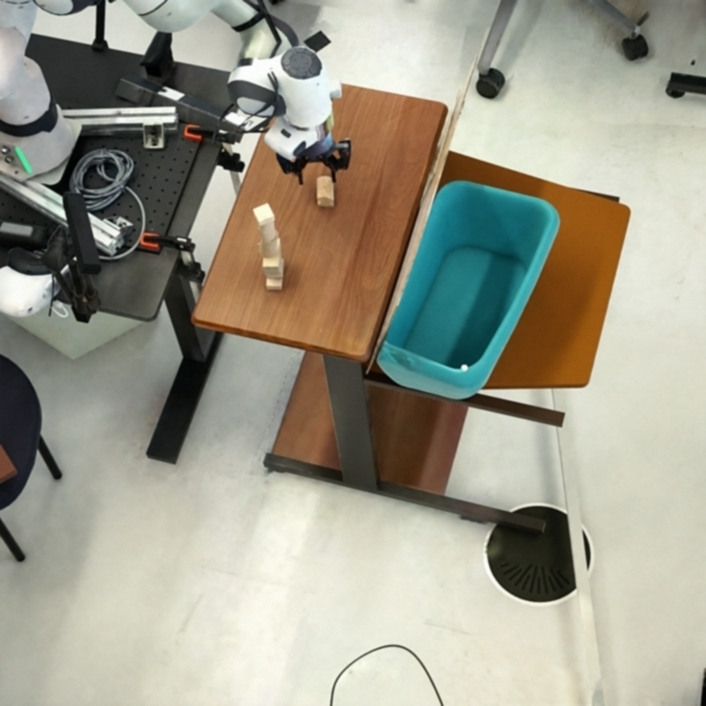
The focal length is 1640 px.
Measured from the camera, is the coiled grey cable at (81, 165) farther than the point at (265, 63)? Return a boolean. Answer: true
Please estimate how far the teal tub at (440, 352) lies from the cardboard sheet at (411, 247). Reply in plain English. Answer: roughly 0.21m
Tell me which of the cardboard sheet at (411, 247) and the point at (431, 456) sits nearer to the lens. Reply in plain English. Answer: That would be the cardboard sheet at (411, 247).
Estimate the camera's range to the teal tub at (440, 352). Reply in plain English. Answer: Looks like 3.16m.
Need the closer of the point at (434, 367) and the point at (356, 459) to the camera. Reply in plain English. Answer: Pretty sure it's the point at (434, 367).
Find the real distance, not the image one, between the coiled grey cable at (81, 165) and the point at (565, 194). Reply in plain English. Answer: Just about 0.97m.
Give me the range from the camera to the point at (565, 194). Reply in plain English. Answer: I'd say 3.32m.
